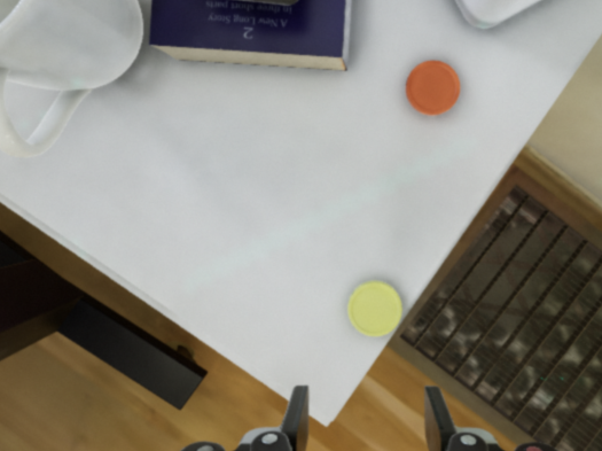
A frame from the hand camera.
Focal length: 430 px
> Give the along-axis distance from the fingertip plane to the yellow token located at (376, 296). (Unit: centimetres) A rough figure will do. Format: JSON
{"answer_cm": 8}
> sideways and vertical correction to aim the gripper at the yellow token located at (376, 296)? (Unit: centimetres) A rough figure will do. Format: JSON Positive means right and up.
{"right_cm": 1, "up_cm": 3}
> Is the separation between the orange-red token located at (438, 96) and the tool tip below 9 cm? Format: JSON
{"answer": false}
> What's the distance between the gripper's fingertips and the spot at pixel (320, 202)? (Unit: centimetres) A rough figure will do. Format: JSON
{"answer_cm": 12}
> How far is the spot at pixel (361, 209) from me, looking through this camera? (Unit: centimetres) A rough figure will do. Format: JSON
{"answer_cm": 26}
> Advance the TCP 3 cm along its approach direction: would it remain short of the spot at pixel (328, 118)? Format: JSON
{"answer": true}
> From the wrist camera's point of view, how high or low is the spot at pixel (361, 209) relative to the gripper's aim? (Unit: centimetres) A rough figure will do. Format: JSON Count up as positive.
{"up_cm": 8}
